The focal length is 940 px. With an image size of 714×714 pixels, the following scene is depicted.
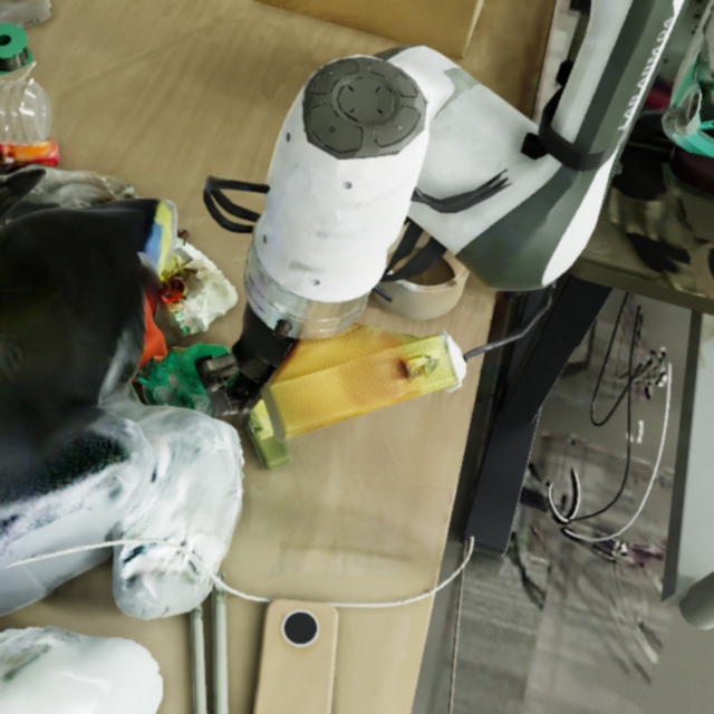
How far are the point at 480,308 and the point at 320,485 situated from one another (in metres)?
0.234

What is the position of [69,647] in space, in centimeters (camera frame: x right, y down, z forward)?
(-19.4, 19.6, 63.2)

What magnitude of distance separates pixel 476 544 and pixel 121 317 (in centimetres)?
92.6

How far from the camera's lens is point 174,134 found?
949 mm

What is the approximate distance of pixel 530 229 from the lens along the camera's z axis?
0.552 meters

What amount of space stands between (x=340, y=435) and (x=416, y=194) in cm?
30.2

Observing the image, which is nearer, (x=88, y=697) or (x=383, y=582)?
(x=88, y=697)

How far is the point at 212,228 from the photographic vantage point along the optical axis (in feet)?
2.948

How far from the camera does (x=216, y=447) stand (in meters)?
0.710

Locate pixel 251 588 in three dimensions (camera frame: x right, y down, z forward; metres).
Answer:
(-0.083, 0.182, 0.738)

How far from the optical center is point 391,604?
0.739m

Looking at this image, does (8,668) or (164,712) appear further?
(164,712)

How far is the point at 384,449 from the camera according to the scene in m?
0.805

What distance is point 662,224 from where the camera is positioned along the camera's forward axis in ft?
2.691

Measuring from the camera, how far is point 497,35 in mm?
1059

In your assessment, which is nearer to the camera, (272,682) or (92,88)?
(272,682)

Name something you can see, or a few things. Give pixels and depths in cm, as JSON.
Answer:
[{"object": "crumpled wrapper", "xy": [191, 287], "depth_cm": 82.8}, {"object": "tan rounded bar", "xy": [299, 681], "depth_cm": 69.7}, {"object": "crumpled plastic wrap", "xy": [191, 442], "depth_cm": 69.6}, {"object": "thin grey-green rods", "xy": [220, 690], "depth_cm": 69.1}]

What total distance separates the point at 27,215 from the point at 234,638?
362mm
